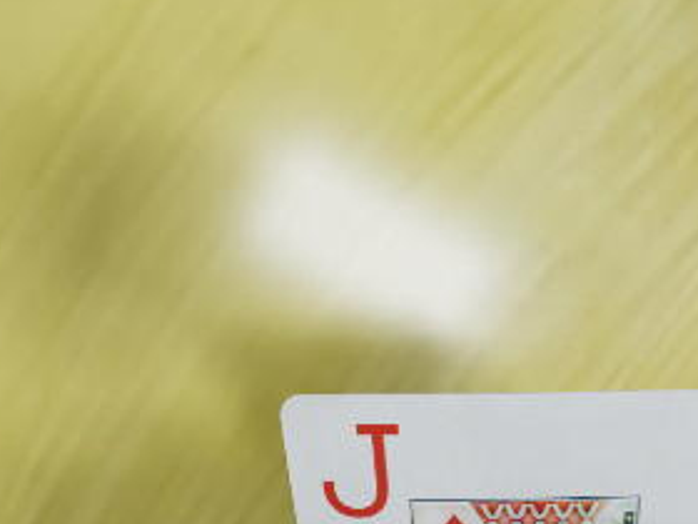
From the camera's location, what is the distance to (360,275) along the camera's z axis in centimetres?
18.2

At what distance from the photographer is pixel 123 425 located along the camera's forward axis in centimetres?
17.6

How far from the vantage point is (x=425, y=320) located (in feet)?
0.603

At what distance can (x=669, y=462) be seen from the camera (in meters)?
0.093

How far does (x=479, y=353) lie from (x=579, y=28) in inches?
3.44

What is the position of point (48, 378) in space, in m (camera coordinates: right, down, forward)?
(-0.072, 0.025, 0.173)

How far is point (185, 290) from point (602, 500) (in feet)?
0.365

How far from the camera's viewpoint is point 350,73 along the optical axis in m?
0.180

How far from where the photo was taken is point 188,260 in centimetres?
17.7

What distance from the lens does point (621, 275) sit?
19.0cm

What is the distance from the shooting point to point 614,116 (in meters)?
0.188

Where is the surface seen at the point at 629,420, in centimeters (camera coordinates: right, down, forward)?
(3.6, 2.0, 9.2)

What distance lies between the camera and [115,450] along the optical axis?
17.6 cm

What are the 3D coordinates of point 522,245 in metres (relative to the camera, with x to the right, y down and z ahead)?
(0.042, -0.004, 0.186)
